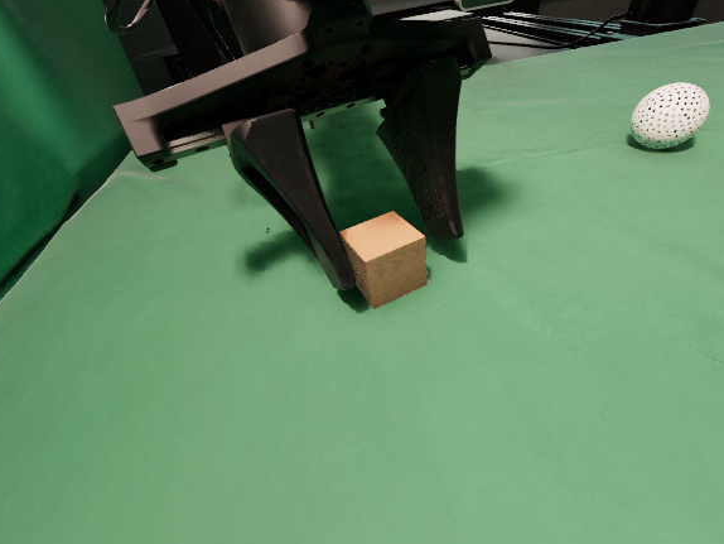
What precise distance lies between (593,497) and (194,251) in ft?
0.784

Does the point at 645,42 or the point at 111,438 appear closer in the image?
the point at 111,438

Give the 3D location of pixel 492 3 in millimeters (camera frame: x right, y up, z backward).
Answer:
(199, 407, -525)

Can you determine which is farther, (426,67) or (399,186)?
(399,186)

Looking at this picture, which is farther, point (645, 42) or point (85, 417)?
point (645, 42)

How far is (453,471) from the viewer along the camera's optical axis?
10.3 centimetres

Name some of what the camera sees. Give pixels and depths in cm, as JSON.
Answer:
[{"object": "white perforated ball", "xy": [679, 95], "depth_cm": 21.5}, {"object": "cube block", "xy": [401, 255], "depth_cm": 15.2}]

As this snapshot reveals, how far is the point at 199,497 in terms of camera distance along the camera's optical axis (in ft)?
0.358

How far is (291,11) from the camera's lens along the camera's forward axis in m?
0.123

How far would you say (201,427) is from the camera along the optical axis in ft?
0.424

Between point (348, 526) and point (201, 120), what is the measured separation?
151mm

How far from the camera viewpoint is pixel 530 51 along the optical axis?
777 mm

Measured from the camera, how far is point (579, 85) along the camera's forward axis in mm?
379

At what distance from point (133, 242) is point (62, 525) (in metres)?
0.195

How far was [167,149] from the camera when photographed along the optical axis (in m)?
0.127

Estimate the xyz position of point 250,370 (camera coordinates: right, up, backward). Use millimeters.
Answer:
(-48, -43, -147)

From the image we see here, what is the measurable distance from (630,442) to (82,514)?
0.177m

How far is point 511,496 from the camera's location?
0.095 meters
